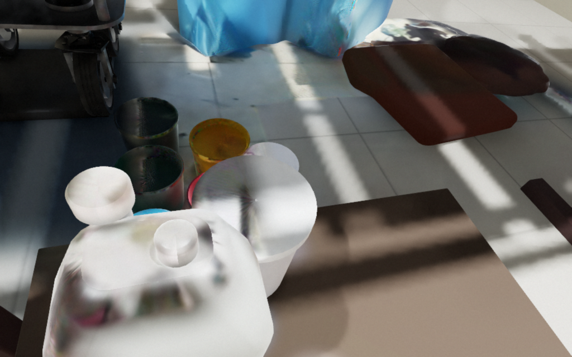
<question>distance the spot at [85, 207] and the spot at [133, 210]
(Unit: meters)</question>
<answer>approx. 0.562 m</answer>
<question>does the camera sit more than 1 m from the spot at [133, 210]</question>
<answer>no</answer>
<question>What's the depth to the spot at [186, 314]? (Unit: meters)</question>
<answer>approx. 0.127 m</answer>
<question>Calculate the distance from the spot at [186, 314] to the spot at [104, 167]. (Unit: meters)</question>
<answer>approx. 0.071 m</answer>
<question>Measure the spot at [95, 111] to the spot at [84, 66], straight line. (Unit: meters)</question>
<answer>approx. 0.105 m</answer>
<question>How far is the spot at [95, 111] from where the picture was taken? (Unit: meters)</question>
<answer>approx. 0.750 m</answer>
